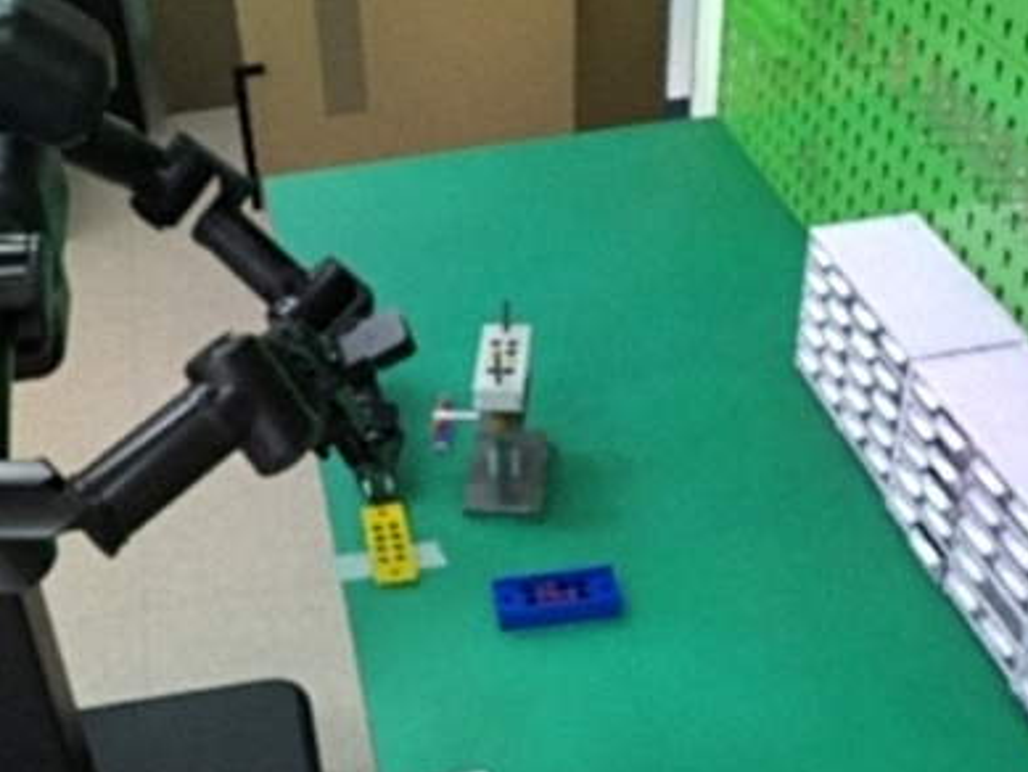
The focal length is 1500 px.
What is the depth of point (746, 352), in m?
2.22
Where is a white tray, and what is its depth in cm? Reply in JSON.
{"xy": [484, 382], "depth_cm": 186.8}
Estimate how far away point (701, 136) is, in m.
2.77
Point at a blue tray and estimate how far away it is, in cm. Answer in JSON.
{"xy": [527, 614], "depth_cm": 178.8}
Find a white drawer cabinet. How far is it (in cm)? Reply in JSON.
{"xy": [854, 308], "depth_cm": 191.1}
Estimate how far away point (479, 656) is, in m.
1.77
